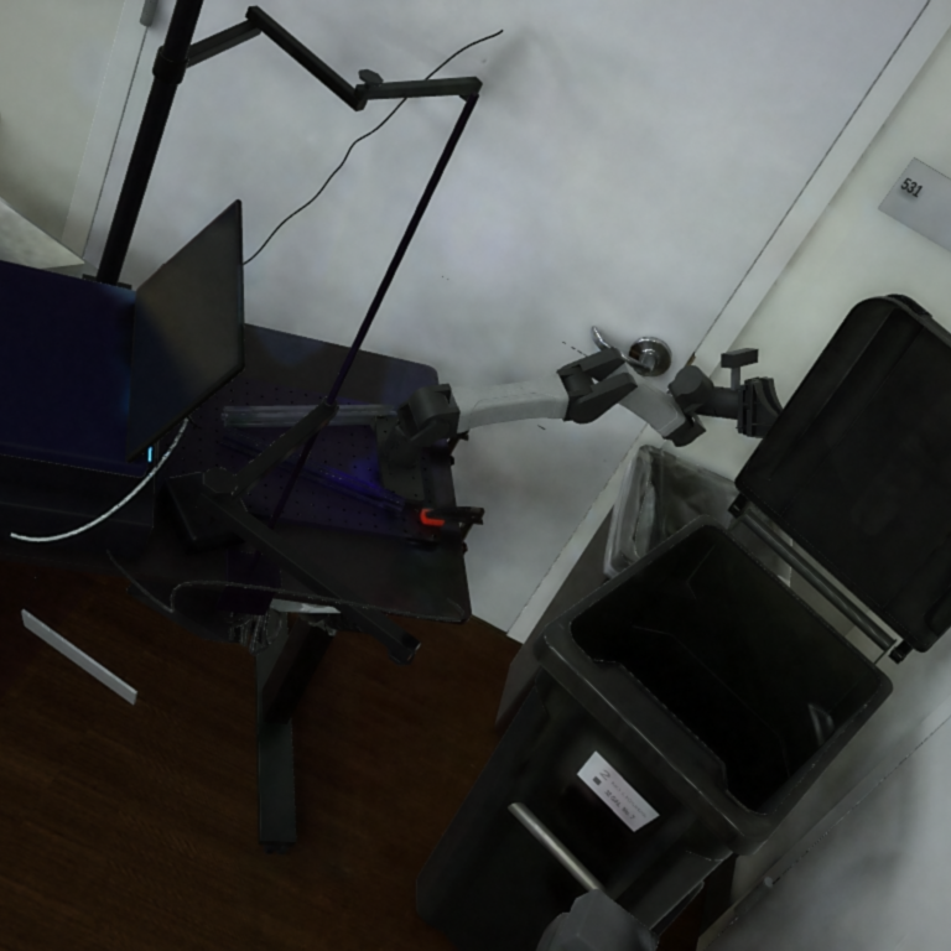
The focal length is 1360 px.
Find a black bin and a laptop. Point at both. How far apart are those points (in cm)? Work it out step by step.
Black bin: at (673, 656), depth ≈ 265.5 cm
Laptop: at (141, 373), depth ≈ 193.4 cm
Difference in the image plane ≈ 93.0 cm
Depth difference = 265.5 - 193.4 = 72.1 cm
Distance = √(difference in the image plane² + depth difference²) = √(93.0² + 72.1²) = 117.7 cm
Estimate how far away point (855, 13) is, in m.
2.278
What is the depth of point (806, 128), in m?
2.409
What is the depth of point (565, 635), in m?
2.131
